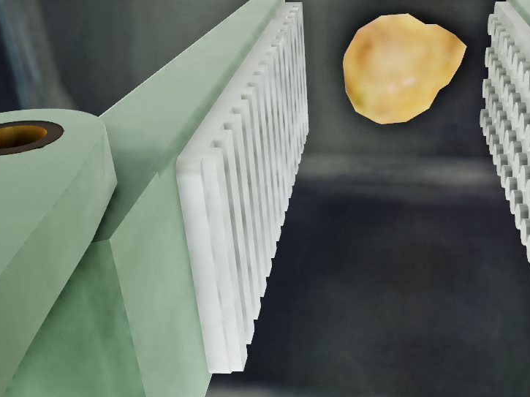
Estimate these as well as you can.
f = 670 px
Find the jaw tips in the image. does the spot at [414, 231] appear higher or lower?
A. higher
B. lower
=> B
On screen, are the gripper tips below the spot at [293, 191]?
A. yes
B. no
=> B
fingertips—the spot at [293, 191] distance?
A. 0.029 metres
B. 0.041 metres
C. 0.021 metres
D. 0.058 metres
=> B
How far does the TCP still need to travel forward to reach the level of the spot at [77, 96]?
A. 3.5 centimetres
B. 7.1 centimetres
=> A
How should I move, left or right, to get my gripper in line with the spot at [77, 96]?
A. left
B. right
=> A
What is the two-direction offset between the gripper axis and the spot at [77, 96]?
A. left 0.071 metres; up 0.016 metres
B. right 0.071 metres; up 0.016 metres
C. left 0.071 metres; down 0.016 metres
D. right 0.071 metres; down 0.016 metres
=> C
